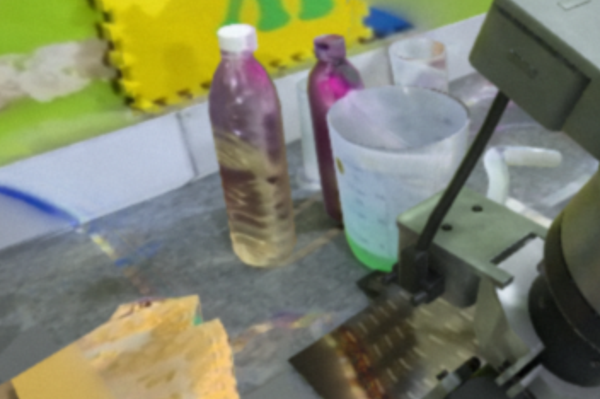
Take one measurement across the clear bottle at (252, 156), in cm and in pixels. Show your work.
Physical size ≈ 5.9 cm
Edge pixels: (218, 161), (286, 152)
Size in the image = √((286 − 218)² + (161 − 152)²) = 69 px
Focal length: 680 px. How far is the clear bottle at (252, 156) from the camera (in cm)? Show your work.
Distance = focal length × physical size / size in the image = 680 × 5.9 / 69 = 58.1 cm
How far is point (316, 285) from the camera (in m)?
0.628
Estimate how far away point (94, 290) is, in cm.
63.3
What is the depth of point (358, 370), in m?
0.536
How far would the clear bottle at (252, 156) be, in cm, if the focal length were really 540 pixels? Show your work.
Distance = focal length × physical size / size in the image = 540 × 5.9 / 69 = 46.2 cm
